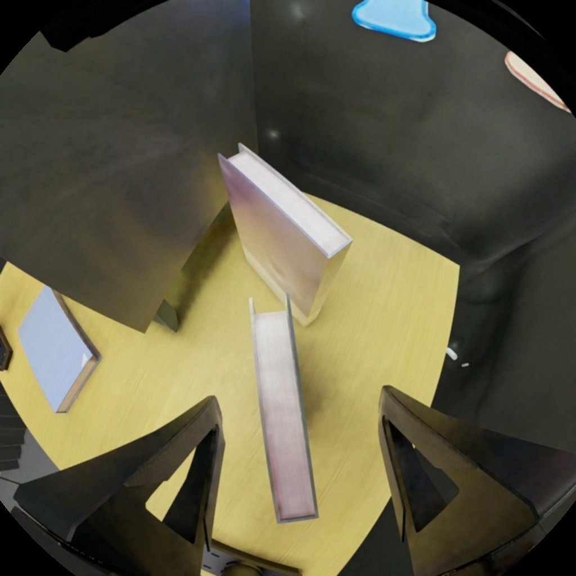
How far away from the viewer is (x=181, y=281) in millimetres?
416

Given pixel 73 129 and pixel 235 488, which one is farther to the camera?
pixel 235 488

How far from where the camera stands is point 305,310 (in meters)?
0.314

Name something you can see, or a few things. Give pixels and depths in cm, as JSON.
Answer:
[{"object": "book", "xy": [283, 371], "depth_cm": 14.8}]

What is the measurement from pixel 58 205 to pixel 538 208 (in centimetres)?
68.6

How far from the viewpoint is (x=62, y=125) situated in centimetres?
7.9

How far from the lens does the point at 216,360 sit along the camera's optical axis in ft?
1.211

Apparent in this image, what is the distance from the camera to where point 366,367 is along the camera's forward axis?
371 mm

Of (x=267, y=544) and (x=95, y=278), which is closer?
(x=95, y=278)

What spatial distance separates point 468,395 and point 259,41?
0.938m

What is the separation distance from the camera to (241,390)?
35.4 centimetres

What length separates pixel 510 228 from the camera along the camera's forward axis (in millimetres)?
371

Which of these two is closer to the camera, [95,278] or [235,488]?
[95,278]

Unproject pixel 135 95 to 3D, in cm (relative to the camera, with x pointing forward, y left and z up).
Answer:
(11.7, 11.2, 14.1)

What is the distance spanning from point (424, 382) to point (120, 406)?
53.2 centimetres

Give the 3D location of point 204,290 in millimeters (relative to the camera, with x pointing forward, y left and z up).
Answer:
(411, 145, -4)

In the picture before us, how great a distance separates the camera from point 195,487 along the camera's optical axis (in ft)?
0.206

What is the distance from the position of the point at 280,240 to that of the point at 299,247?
0.105 ft
